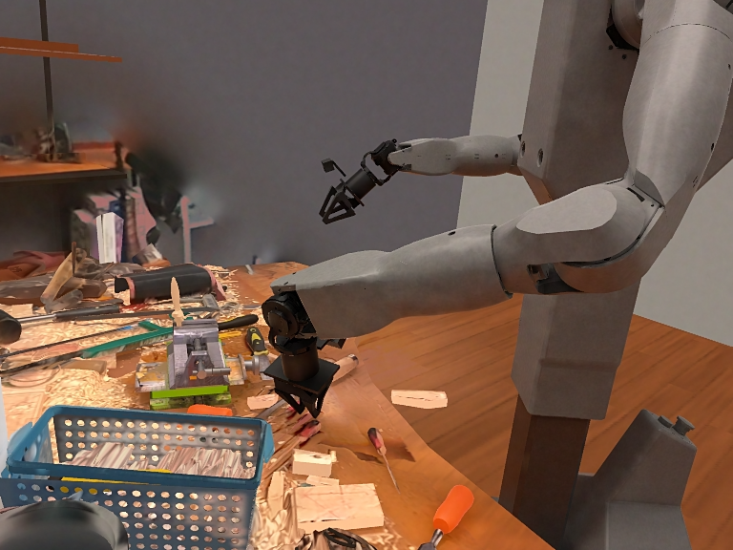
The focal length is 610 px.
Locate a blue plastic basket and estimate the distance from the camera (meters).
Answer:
(32, 469), 0.660 meters

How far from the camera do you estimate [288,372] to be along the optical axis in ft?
3.080

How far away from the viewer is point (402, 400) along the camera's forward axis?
3.586ft

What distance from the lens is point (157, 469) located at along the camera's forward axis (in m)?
0.770

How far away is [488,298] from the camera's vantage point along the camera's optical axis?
2.443 ft

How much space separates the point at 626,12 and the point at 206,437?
0.872m

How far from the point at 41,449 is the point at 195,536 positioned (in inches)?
8.88

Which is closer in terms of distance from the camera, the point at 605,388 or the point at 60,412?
the point at 60,412

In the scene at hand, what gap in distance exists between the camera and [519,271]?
713 millimetres

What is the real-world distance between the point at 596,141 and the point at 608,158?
3.8 cm

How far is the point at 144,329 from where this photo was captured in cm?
126.5

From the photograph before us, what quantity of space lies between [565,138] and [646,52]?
0.264 metres

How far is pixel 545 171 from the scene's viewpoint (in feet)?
3.454

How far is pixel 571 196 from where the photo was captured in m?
0.695

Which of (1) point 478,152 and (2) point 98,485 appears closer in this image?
(2) point 98,485

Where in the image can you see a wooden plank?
(359, 507)

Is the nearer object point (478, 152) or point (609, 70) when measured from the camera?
point (609, 70)

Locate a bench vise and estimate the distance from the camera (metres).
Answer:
(192, 381), 0.959 metres

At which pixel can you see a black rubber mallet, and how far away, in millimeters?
[10, 331], 1141 millimeters

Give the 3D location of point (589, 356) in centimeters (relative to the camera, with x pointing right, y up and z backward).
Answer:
(42.2, -15.5, -116.2)

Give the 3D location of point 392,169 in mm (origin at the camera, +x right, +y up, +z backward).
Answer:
(63, 254, -1481)
